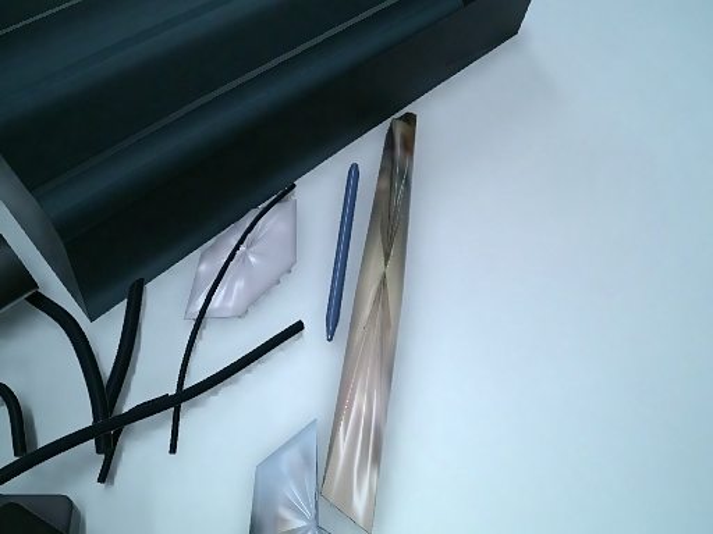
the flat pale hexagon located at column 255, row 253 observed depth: 0.271 m
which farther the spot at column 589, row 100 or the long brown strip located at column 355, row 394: the spot at column 589, row 100
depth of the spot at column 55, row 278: 0.261 m
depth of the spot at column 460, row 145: 0.328 m
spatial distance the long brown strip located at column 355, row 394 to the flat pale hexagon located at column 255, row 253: 0.069 m
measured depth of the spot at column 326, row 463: 0.233 m
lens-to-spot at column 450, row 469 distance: 0.242 m
